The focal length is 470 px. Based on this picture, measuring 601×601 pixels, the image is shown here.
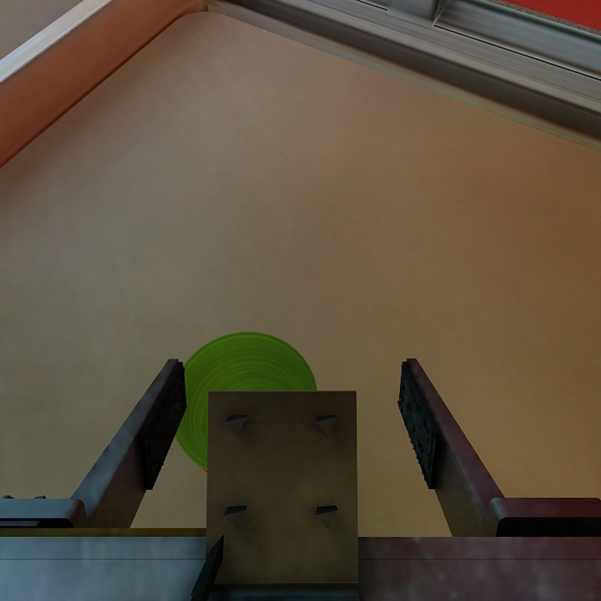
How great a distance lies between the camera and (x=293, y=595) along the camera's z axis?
0.082 m

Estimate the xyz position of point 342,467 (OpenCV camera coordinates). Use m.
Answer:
(0.008, 0.030, 0.085)

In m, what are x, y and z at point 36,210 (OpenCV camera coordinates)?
(-0.254, -0.086, 0.456)

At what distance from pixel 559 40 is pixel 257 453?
0.584m

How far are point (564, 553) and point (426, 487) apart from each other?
0.852ft

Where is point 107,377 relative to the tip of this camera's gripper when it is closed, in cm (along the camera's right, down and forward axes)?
(-15.0, 2.6, 17.5)

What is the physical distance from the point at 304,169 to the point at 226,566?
1.427ft

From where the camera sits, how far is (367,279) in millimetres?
417

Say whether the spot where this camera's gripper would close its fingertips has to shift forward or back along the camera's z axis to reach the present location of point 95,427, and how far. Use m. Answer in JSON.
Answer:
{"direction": "forward", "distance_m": 0.156}

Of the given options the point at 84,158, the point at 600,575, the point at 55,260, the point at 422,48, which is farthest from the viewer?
the point at 422,48

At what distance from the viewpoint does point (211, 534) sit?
0.084 metres

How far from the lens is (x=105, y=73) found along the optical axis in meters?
0.552

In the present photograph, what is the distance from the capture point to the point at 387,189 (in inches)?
18.36

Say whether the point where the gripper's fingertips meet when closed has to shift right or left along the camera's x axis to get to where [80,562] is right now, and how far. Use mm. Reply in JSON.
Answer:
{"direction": "left", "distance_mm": 39}

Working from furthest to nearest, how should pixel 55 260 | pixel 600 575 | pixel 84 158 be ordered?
pixel 84 158 → pixel 55 260 → pixel 600 575

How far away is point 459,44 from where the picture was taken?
0.509 metres

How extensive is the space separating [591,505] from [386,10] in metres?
0.565

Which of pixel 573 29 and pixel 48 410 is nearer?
pixel 48 410

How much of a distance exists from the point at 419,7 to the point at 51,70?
0.397 meters

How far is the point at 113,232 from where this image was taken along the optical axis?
44.3 cm

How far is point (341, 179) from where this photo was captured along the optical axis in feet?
1.551

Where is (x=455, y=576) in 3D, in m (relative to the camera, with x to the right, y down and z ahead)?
(0.029, 0.051, 0.088)

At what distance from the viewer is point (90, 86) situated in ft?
1.779

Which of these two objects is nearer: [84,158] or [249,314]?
[249,314]

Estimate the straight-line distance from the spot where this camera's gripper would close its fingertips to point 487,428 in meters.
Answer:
0.220

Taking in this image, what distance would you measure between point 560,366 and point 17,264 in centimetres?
47.3
